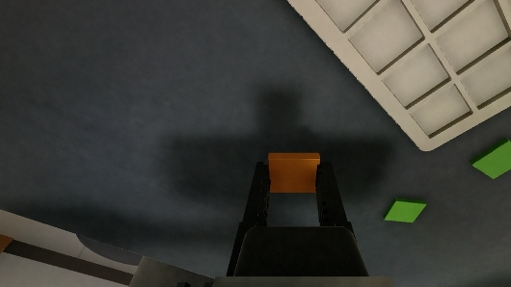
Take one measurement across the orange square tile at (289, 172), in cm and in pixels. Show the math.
True size ≈ 2.5 cm
Endpoints: (268, 172), (316, 172)
Size in pixels = 316 − 268 = 48 px
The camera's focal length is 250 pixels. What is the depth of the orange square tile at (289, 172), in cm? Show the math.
Distance = focal length × true size ÷ size in pixels = 250 × 2.5 ÷ 48 = 13.0 cm
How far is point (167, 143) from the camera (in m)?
0.170
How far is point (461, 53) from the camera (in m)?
0.126
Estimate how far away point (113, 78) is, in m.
0.141
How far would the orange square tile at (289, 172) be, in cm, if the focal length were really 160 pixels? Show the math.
Distance = focal length × true size ÷ size in pixels = 160 × 2.5 ÷ 48 = 8.3 cm
